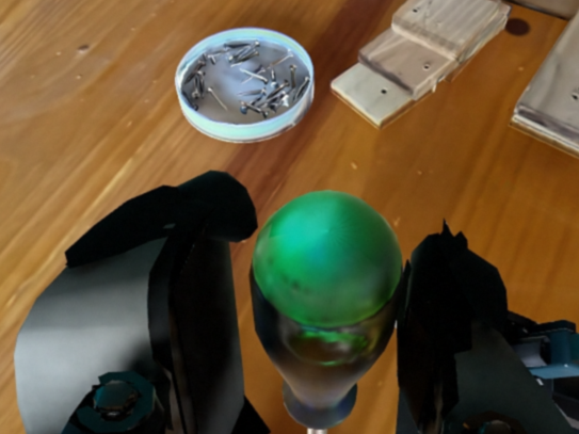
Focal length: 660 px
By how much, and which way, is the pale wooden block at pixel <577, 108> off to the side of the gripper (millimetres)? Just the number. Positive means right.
147
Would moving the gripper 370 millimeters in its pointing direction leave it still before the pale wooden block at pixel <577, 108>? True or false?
false
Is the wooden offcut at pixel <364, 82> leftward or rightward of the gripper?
right
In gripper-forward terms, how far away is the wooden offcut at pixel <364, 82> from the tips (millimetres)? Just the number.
296
